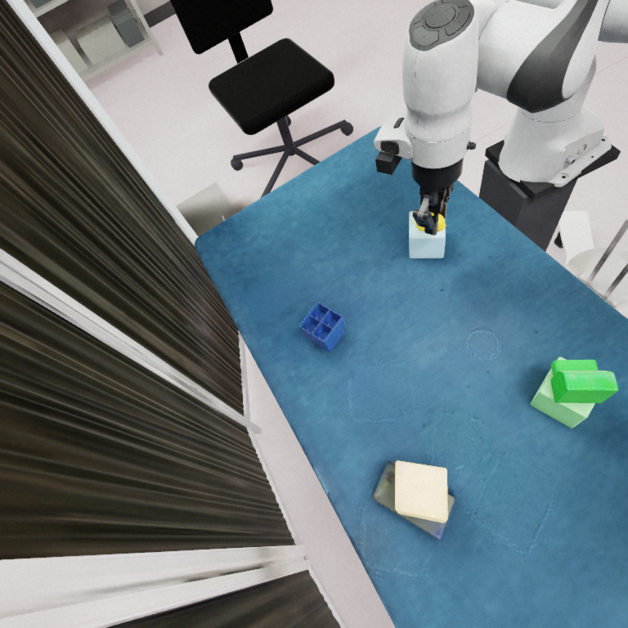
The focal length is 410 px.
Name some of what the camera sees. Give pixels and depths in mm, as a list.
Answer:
- yellow cube (420, 502): 559 mm
- green toy block (577, 373): 576 mm
- blue square container (325, 333): 813 mm
- light green cube (567, 414): 630 mm

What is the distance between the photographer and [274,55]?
1.822 meters

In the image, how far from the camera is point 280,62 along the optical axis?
178.5 centimetres

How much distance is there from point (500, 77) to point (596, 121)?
49.3 centimetres

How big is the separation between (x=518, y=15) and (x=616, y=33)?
25.0 centimetres

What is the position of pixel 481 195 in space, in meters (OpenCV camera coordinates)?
(0.424, -0.300, 1.048)

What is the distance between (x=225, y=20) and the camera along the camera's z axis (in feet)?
5.680

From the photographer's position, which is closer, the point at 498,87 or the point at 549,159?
the point at 498,87

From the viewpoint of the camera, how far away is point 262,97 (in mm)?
1693

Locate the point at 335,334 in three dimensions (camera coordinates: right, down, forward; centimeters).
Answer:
(4.1, 3.8, 78.8)

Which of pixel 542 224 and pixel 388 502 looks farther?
pixel 542 224

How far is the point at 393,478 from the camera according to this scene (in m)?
0.658

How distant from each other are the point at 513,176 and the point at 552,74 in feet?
1.560

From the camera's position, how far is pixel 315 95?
1.681 meters

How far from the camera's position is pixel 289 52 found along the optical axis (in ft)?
5.922

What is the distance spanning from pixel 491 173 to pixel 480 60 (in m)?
0.510

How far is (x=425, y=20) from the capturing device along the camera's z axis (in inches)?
18.21

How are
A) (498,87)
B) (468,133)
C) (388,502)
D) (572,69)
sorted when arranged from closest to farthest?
(572,69), (498,87), (468,133), (388,502)
